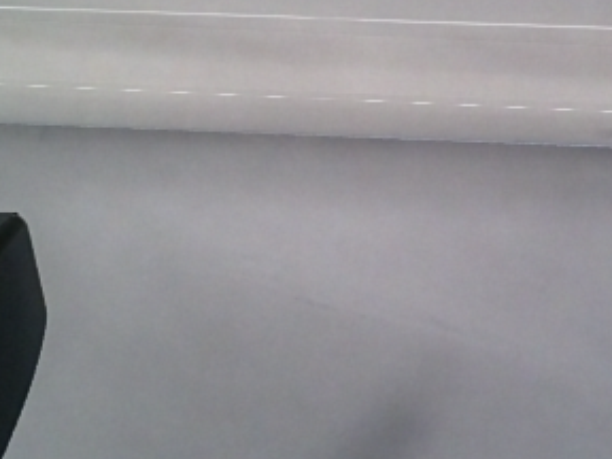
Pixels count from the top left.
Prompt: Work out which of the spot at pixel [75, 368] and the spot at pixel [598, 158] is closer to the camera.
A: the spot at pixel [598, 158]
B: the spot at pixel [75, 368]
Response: A: the spot at pixel [598, 158]

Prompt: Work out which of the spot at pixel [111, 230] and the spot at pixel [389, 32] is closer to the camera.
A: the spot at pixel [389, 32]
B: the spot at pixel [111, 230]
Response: A: the spot at pixel [389, 32]

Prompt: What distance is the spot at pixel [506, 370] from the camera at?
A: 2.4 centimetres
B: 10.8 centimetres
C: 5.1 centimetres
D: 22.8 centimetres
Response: D: 22.8 centimetres

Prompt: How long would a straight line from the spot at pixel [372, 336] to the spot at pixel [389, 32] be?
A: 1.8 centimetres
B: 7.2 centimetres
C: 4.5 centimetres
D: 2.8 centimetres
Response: B: 7.2 centimetres

